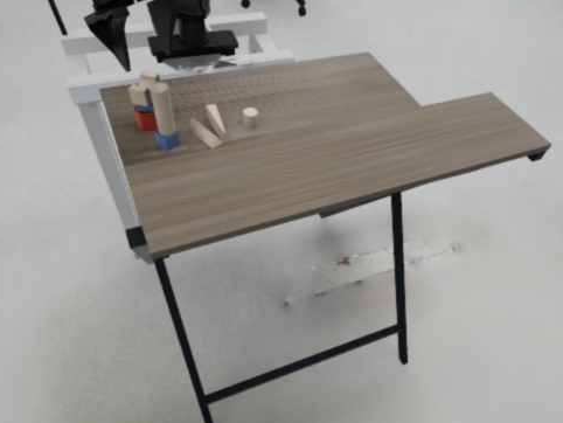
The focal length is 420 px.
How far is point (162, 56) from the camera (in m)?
0.96
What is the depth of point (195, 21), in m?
0.93
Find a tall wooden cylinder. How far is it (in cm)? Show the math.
Position in the image: (169, 129)
Endpoints: (157, 81), (168, 135)
Size in the image = sqrt((168 - 157)**2 + (135 - 81)**2) = 55 px
True size ~ 9.3 cm
Depth = focal length * true size / size in the image = 420 * 9.3 / 55 = 71.0 cm
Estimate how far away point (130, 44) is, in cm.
105.7
